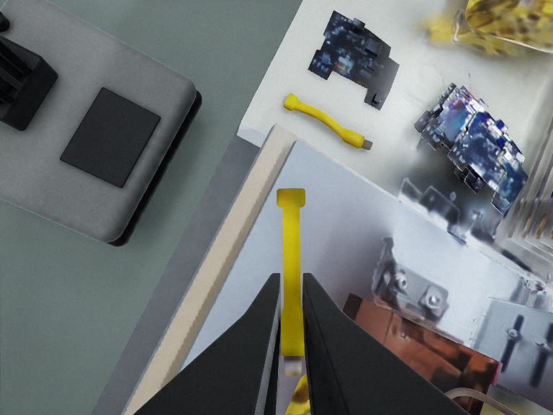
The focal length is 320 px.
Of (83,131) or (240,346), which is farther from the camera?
(83,131)

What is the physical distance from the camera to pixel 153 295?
0.718 ft

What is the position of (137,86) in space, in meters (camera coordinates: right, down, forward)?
(-0.341, -0.297, 0.785)

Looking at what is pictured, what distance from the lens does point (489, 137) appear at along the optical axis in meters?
0.224

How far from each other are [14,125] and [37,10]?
29.1cm

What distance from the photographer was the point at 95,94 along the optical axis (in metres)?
0.763

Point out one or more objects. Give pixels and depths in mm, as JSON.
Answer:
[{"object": "yellow flat cable", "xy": [290, 347], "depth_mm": 113}, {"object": "blue circuit board", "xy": [487, 132], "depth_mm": 224}]

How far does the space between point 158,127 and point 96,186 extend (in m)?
0.200

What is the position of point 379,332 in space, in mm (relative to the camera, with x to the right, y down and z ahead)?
(52, 62, 160)

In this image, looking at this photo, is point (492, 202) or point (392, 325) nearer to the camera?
point (392, 325)

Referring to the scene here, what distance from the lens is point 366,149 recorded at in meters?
0.223

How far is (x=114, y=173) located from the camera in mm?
754

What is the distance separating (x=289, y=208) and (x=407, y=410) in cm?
8.0

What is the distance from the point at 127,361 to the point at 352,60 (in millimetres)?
256

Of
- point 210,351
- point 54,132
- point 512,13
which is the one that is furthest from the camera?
point 54,132

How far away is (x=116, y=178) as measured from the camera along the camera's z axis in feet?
2.476

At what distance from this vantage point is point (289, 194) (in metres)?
0.119

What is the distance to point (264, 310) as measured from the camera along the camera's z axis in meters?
0.081
